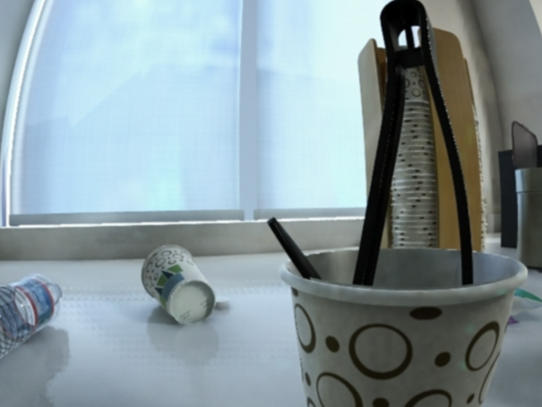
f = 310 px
Between the cup at pixel (185, 288) and the spot at (210, 240), the nearer to the camera turns out to be the cup at pixel (185, 288).
Between the black plastic spoon at pixel (278, 229) and the spot at (257, 376), the nearer to the camera turns out to be the black plastic spoon at pixel (278, 229).
Between the spot at (417, 169) and the spot at (366, 358), the nearer to the camera turns out to be the spot at (366, 358).
Between the spot at (249, 308) and the spot at (422, 401), the nearer to the camera turns out to be the spot at (422, 401).
The camera is separated from the spot at (353, 254) by 0.14 m.
The straight-line distance between the cup at pixel (185, 288) and the black plastic spoon at pixel (278, 229) is 0.30 m.
The actual distance between the spot at (353, 254) and the spot at (210, 240) is close to 0.85 m.
